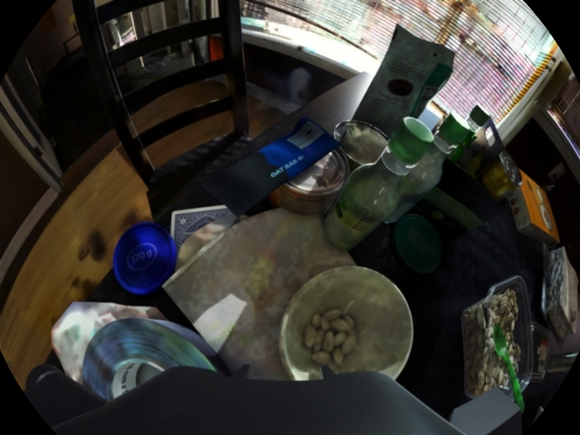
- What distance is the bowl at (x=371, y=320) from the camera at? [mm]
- 191 mm
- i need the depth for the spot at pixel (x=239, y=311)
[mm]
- 197 mm
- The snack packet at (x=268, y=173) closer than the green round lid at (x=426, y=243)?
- yes
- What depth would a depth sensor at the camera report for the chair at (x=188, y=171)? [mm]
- 613 mm
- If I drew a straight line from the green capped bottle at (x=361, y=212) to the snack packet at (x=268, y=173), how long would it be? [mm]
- 89 mm
